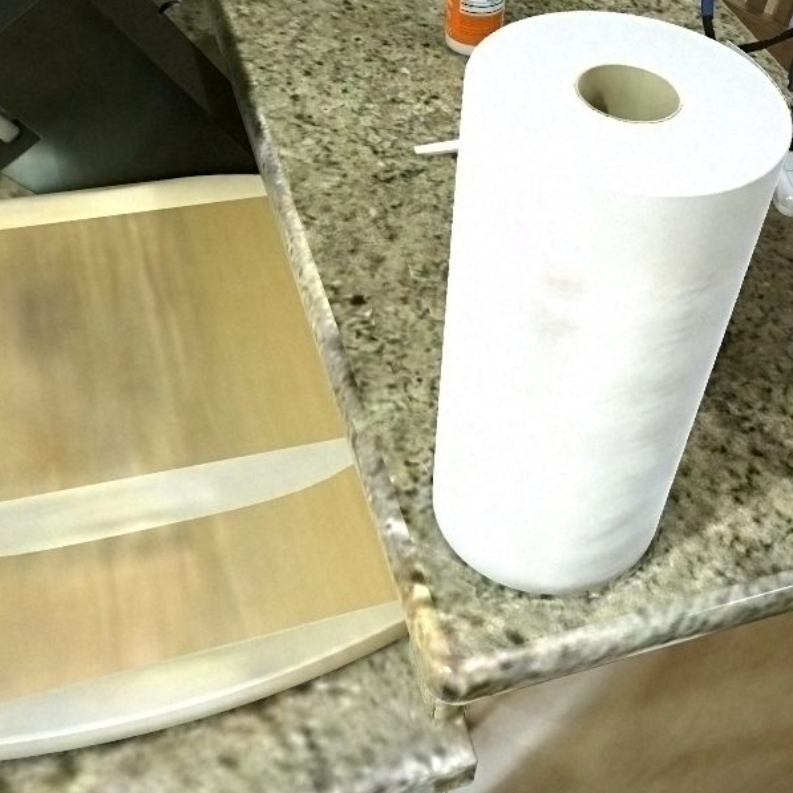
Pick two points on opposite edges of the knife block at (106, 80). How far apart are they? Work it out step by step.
Physical span ≈ 19.9 cm
Opposite edges: (8, 176), (170, 19)
Apparent span = √((170 − 8)² + (176 − 19)²) = 226 px
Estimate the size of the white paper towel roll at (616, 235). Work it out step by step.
Physical span ≈ 29.7 cm
Opposite edges: (587, 589), (635, 16)
Apparent span = √((635 − 587)² + (589 − 16)²) = 575 px
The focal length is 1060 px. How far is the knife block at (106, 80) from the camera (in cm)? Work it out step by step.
Distance from the camera = focal length × physical span ÷ apparent span = 1060 × 19.9 ÷ 226 = 93.3 cm
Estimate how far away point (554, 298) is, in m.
0.433
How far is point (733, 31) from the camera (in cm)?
104.1
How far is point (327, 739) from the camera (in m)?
0.641
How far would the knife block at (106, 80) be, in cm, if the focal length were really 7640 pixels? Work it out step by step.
Distance from the camera = focal length × physical span ÷ apparent span = 7640 × 19.9 ÷ 226 = 672.7 cm
